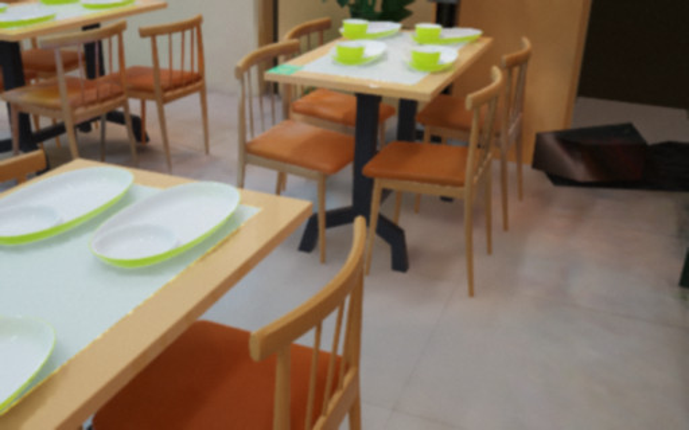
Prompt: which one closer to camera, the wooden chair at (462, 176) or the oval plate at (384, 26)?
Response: the wooden chair

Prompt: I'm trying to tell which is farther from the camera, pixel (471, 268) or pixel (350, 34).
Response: pixel (350, 34)

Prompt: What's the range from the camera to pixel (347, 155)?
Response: about 2.87 m

